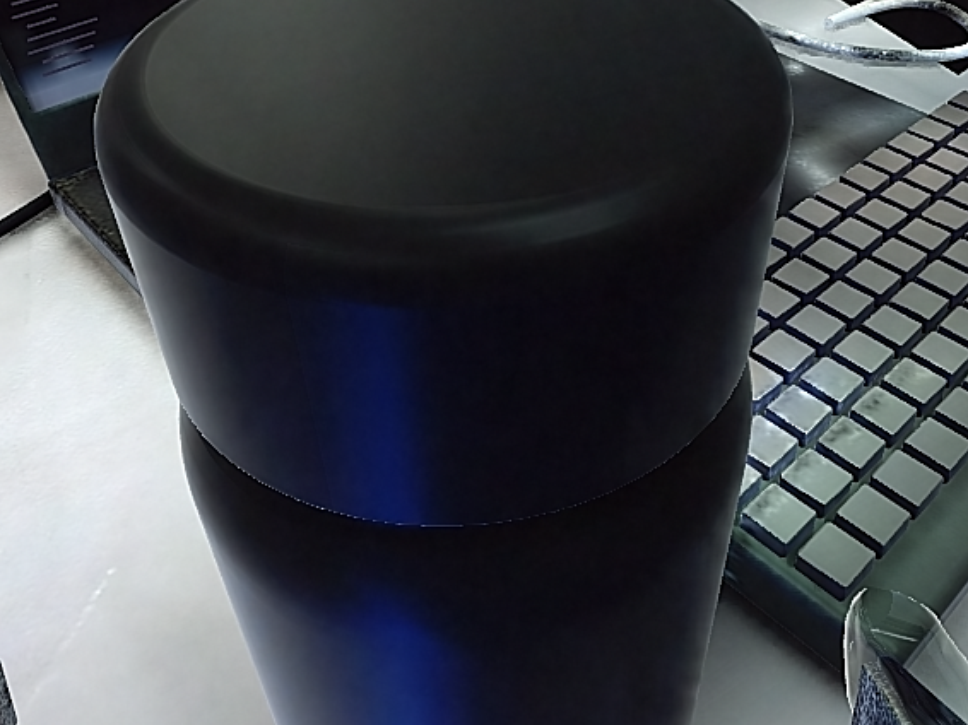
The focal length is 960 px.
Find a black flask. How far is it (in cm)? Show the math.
Pixel: (515, 609)
Edge pixels: (180, 406), (752, 406)
Apparent size = 752 - 180 = 572 px
True size ~ 6.0 cm
Distance from the camera = focal length * true size / apparent size = 960 * 6.0 / 572 = 10.1 cm
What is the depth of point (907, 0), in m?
0.607
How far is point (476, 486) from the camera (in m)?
0.084
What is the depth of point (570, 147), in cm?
7.8
